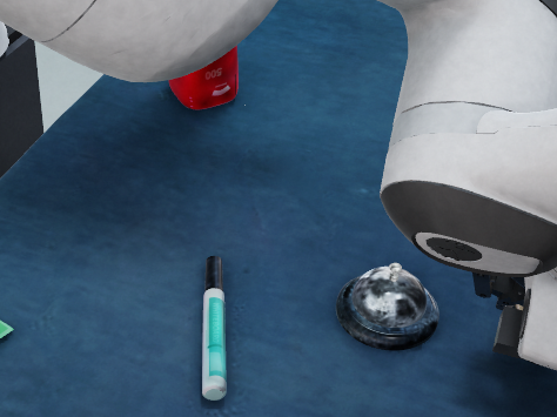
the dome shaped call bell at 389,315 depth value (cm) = 83.4
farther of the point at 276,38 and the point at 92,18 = point at 276,38
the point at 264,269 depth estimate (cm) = 90.0
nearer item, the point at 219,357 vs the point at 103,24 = point at 103,24
